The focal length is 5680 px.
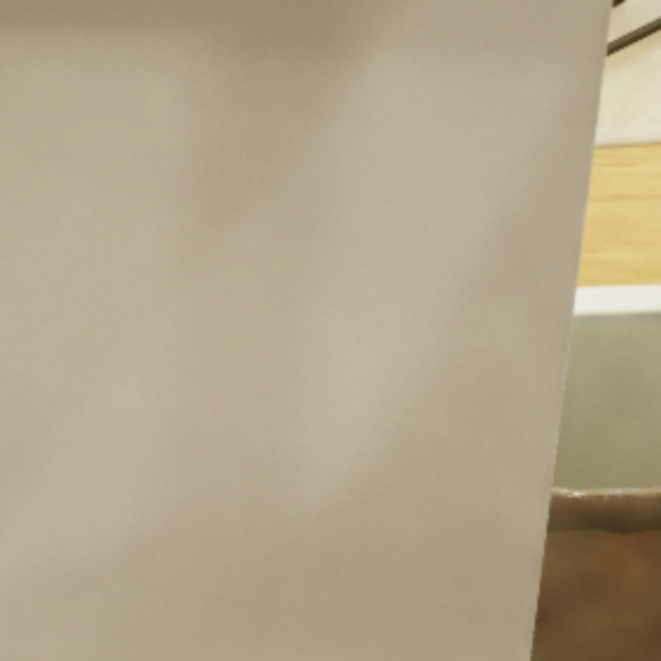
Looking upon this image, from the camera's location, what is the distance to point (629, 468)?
3.591 feet

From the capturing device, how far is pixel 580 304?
3.546 feet

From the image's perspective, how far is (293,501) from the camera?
69.3 cm

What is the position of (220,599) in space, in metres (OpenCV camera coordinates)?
(-0.013, 0.033, 0.695)

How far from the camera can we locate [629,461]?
3.589ft

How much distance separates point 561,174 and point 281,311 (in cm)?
3.8

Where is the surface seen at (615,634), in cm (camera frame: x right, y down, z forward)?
(5.2, 5.6, 103.9)

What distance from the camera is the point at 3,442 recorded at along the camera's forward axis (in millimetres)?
677

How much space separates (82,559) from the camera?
68.7 cm

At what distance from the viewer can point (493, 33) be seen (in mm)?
676

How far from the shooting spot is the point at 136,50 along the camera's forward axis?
2.173 feet

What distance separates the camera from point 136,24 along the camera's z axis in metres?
0.66

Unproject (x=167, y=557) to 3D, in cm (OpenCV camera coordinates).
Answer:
(-2.0, 2.8, 69.0)
